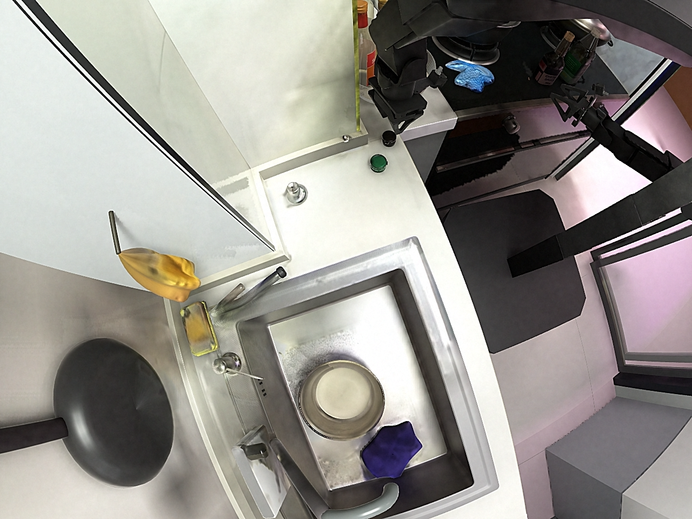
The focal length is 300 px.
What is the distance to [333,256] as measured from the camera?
0.583 m

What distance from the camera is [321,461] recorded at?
66.0 centimetres

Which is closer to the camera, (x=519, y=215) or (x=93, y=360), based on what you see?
(x=93, y=360)

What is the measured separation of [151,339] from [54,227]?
30.5 cm

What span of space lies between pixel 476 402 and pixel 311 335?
422 millimetres

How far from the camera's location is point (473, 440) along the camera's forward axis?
48.9 centimetres

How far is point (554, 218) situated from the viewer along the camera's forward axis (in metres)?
1.125

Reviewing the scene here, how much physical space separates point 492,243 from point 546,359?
0.725m

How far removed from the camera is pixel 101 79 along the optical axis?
4.79 inches

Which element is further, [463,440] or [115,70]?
[463,440]

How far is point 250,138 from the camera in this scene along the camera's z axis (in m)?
0.500

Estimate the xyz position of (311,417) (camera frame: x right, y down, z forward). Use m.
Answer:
(-0.080, 0.369, 0.630)

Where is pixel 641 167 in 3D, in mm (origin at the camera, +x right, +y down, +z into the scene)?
(746, -233, 467)

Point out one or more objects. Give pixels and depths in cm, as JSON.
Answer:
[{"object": "yellow sponge", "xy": [193, 320], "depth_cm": 54.0}, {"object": "blue cloth", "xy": [477, 78], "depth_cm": 65.6}, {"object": "tap", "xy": [268, 478], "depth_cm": 41.7}, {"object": "purple cloth", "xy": [377, 462], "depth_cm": 62.9}, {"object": "frying pan", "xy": [137, 436], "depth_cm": 26.6}, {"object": "dark bottle", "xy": [583, 51], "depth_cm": 52.1}]

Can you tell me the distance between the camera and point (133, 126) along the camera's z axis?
0.167 metres

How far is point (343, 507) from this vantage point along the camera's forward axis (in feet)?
1.781

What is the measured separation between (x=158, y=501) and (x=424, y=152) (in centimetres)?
99.5

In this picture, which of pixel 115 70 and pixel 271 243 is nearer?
pixel 115 70
